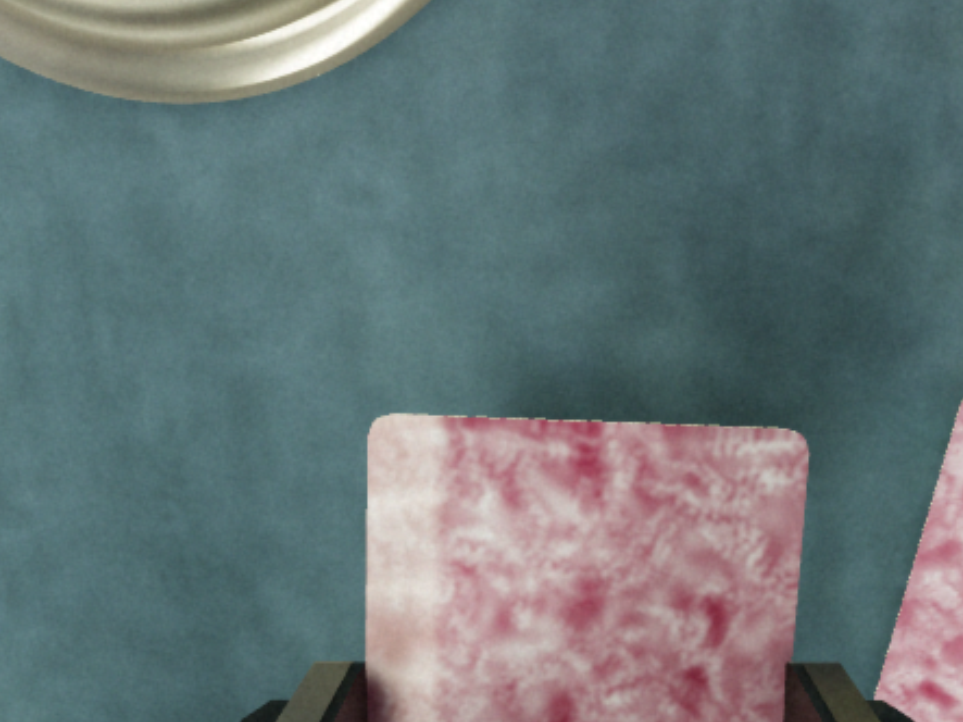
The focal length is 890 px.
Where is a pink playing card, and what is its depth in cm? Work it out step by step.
Pixel: (651, 694)
Edges: (365, 666), (784, 671)
Size in pixels = √((784 − 365)² + (671 − 666)²) = 419 px
Physical size ≈ 5.6 cm
Distance from the camera = focal length × physical size ÷ size in pixels = 890 × 5.6 ÷ 419 = 11.9 cm
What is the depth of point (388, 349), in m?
0.169
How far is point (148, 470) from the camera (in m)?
0.178
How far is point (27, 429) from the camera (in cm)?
17.8
